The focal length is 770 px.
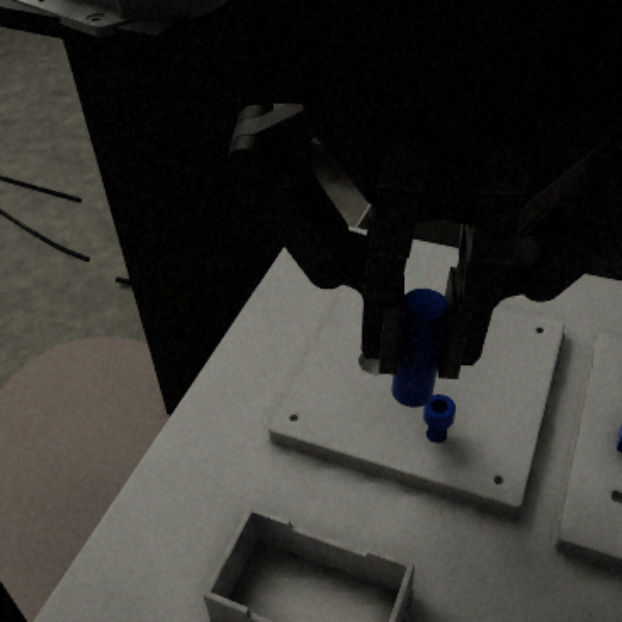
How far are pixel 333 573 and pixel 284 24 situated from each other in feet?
0.750

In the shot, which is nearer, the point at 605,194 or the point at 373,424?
the point at 605,194

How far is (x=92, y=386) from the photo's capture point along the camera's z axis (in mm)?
1148

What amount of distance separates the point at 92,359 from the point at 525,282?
1.035 m

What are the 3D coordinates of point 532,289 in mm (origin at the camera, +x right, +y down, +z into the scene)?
(70, -7, 245)

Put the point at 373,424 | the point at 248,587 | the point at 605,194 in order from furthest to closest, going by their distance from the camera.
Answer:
1. the point at 373,424
2. the point at 248,587
3. the point at 605,194

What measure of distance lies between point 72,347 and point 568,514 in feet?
3.373

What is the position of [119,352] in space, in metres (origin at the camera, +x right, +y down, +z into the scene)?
(-0.301, 0.065, 1.197)

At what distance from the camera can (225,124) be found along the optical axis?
754 mm

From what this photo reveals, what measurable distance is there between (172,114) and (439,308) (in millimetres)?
509

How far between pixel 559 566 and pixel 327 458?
0.101m

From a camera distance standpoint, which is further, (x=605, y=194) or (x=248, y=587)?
(x=248, y=587)

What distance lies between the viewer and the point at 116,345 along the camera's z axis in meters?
1.209

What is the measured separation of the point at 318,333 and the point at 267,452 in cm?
7.6

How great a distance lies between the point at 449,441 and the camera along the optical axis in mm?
329

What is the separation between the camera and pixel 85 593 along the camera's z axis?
295mm

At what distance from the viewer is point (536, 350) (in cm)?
36.4

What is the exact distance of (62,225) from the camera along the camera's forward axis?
195.0cm

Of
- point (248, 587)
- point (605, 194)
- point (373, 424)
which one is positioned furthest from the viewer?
point (373, 424)

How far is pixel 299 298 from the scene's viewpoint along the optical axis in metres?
0.411

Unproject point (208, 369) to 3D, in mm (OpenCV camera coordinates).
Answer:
(-51, 29, 376)

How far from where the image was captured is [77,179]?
210.3 centimetres
